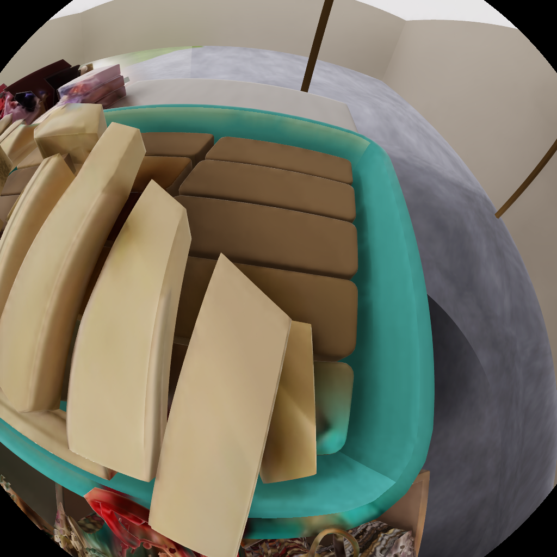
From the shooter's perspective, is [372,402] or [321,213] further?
[321,213]

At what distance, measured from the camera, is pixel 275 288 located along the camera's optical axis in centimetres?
13.1

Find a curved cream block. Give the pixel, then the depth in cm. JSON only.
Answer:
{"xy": [107, 174], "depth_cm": 8.3}

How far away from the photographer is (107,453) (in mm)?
43

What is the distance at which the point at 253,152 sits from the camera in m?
0.20

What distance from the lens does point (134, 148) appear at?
10.0cm

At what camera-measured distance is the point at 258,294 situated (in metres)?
0.08

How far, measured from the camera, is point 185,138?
19.6cm

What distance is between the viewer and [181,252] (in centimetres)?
9.3

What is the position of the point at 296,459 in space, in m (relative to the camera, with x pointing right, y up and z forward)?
(0.007, -0.074, 0.078)

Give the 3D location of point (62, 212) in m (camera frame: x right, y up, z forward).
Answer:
(-0.096, 0.029, 0.072)

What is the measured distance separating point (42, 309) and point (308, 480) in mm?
138

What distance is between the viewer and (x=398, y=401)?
10.1 centimetres

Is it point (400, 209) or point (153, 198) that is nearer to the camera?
point (153, 198)

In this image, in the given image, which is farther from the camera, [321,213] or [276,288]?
[321,213]

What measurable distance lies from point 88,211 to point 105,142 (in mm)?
57

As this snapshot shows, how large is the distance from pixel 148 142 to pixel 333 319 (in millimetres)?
232

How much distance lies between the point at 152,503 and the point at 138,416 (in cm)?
3.0
